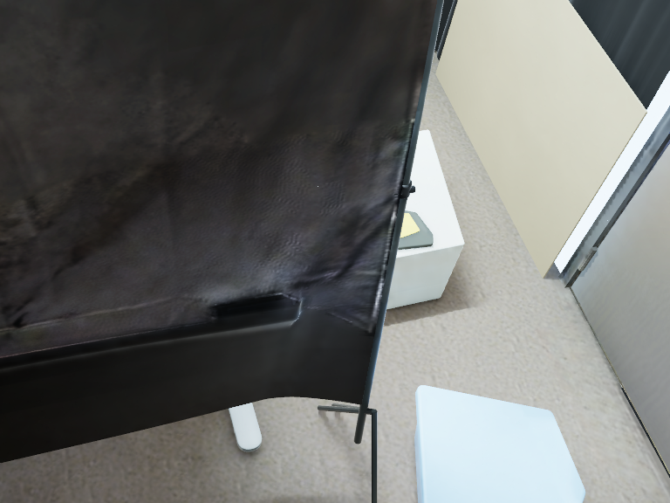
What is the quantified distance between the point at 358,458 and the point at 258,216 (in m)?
1.179

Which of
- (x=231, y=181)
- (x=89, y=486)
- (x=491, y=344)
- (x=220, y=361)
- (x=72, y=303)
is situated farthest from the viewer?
(x=491, y=344)

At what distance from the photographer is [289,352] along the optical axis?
5.832 ft

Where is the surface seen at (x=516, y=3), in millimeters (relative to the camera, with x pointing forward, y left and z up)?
(2646, -620, 844)

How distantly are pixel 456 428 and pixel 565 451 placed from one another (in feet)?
1.003

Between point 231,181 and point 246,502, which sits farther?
point 246,502

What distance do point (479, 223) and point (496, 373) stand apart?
616 millimetres

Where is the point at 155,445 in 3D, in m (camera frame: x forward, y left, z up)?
(2.243, 0.519, -0.561)

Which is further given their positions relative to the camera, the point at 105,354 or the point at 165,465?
the point at 165,465

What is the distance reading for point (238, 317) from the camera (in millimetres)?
1528

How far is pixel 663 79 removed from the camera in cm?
207.7

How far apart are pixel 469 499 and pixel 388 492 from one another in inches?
12.39

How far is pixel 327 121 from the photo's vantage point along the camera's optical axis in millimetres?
1227

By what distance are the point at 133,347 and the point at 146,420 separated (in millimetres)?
392

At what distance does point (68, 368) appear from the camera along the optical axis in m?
1.533

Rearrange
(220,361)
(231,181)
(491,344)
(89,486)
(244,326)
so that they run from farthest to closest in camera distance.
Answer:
(491,344), (89,486), (220,361), (244,326), (231,181)

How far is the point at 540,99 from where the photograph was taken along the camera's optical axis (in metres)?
2.603

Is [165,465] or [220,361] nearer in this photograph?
[220,361]

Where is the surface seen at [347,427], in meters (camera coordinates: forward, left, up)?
(2.353, -0.038, -0.533)

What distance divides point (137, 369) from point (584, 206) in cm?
152.3

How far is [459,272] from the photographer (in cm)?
274.8

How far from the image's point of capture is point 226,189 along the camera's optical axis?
4.175ft

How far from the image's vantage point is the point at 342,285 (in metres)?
1.583
